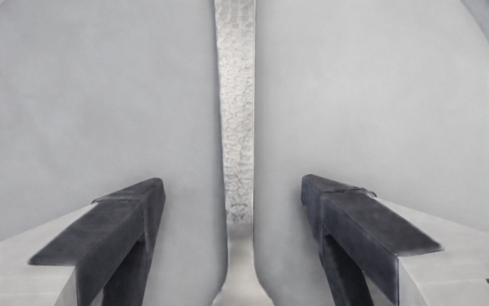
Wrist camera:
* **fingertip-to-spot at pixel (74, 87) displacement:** 5cm left / 2cm up / 3cm forward
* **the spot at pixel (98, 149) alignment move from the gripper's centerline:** 5cm left / 1cm up
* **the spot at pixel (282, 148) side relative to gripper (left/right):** Right
